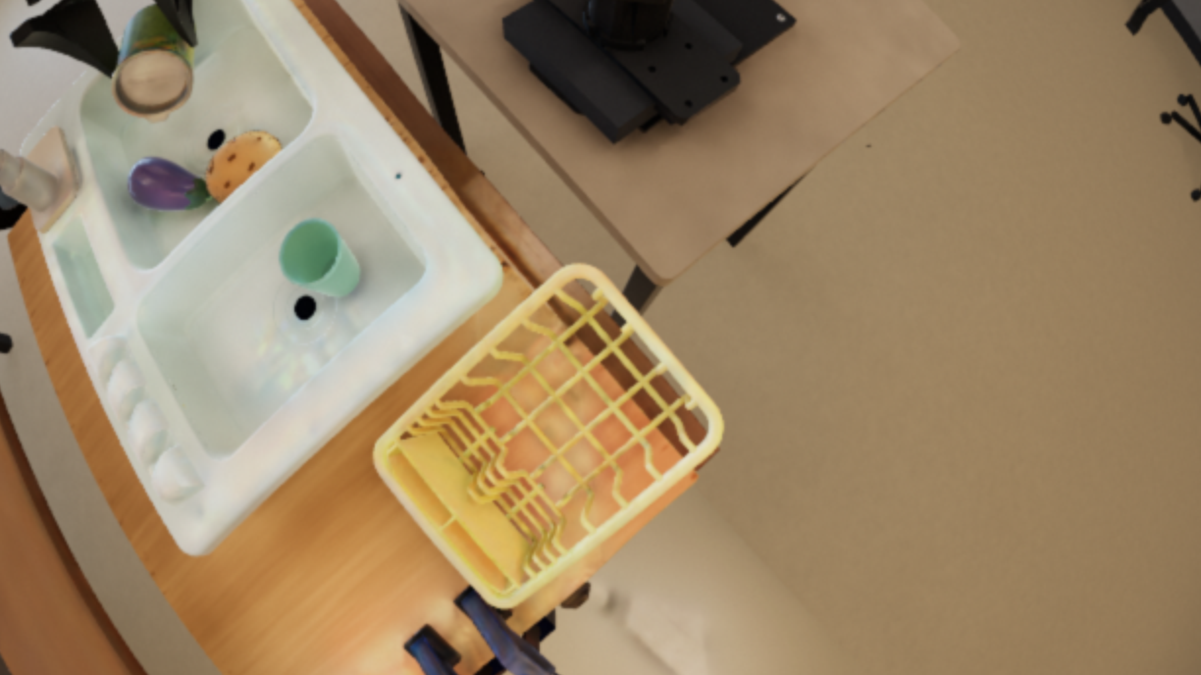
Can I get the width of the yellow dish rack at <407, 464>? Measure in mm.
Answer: The yellow dish rack at <407, 464>: about 130 millimetres.
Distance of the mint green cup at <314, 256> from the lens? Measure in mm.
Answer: Close to 318 millimetres.
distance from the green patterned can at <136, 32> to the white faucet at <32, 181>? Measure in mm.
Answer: About 127 millimetres.
